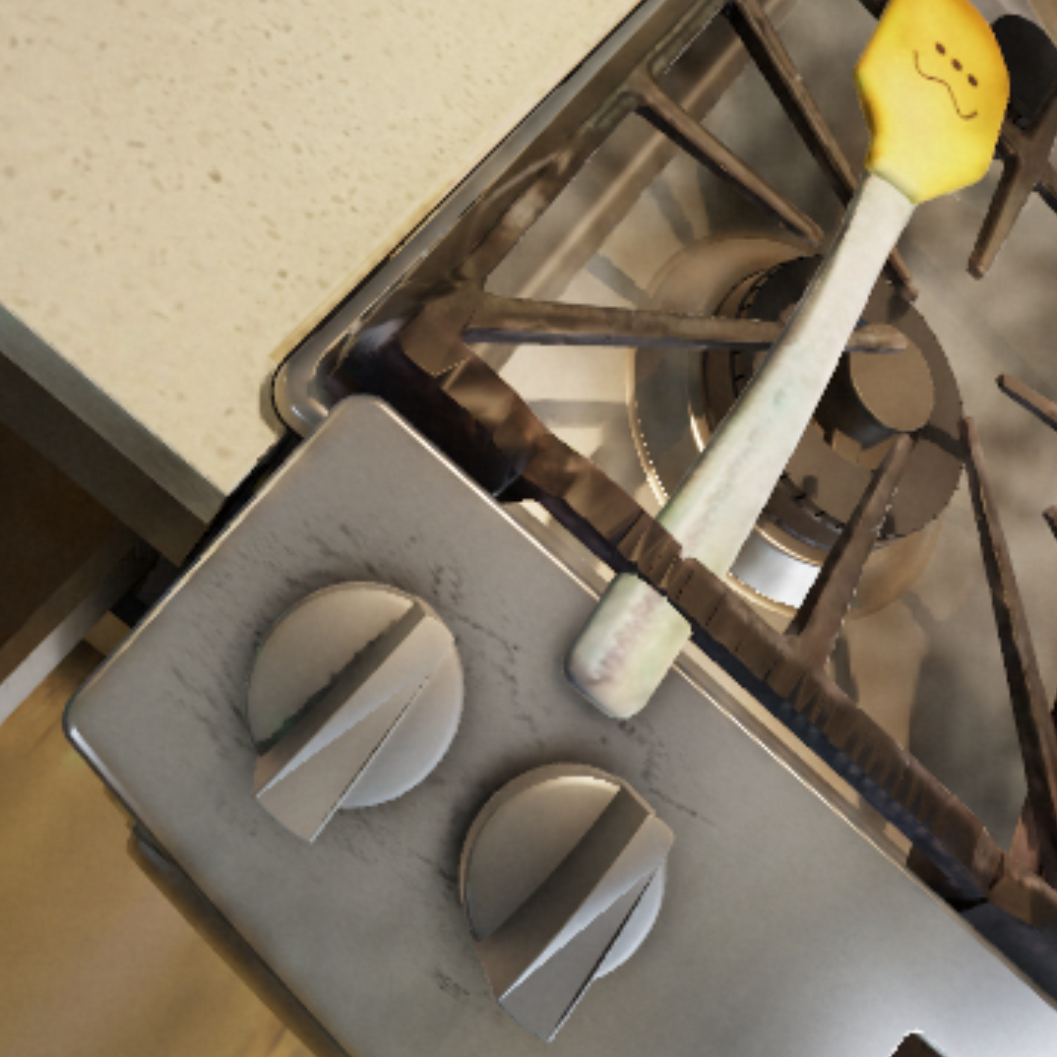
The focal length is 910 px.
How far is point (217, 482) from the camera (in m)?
0.24
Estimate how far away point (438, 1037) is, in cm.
22.7
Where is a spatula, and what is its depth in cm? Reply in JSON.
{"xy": [904, 87], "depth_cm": 32.0}
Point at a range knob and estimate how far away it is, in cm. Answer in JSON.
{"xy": [314, 724], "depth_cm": 19.3}
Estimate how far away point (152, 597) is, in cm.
66.8
